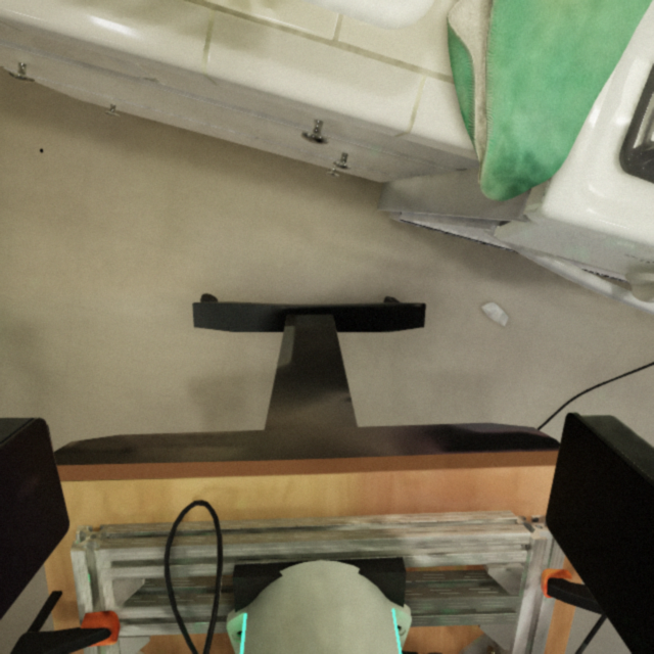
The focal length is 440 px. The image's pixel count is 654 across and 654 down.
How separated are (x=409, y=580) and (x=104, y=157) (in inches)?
47.66

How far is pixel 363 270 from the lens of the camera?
4.239 ft

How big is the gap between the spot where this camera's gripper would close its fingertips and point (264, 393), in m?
1.34

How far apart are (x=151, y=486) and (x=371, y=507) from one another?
23.0 cm

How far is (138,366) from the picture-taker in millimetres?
1351

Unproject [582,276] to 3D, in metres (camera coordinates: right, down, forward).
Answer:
(0.306, -0.061, 0.530)

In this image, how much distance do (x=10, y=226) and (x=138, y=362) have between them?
501mm

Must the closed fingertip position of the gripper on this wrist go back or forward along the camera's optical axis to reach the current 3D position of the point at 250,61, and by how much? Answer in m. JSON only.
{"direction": "forward", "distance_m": 0.238}

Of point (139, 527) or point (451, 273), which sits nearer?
point (139, 527)

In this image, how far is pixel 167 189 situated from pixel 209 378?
564 millimetres

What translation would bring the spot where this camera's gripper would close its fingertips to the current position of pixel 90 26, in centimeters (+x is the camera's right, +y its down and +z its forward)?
(-16.1, -22.8, 22.7)

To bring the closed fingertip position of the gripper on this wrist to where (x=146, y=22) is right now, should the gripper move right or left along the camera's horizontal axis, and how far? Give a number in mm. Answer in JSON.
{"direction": "left", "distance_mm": 123}

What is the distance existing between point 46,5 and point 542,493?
2.008 ft

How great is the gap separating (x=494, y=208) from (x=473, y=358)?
1.01m

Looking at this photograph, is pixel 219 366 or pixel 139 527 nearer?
pixel 139 527

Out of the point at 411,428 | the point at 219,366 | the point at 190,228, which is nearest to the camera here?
the point at 411,428

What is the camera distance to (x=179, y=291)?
50.74 inches

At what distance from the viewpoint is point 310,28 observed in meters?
0.31

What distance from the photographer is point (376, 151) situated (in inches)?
22.12

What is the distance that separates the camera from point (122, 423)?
4.612ft

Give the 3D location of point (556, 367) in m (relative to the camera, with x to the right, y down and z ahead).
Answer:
(0.730, 0.128, 1.409)

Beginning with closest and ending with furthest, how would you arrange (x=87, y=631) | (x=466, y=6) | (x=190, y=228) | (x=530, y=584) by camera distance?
1. (x=466, y=6)
2. (x=87, y=631)
3. (x=530, y=584)
4. (x=190, y=228)

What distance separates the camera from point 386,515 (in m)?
0.48

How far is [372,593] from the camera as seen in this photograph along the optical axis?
16.79 inches

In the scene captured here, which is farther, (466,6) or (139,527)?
(139,527)

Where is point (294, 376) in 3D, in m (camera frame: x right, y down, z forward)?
(-0.057, 0.088, 0.783)

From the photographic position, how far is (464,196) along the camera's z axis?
0.54m
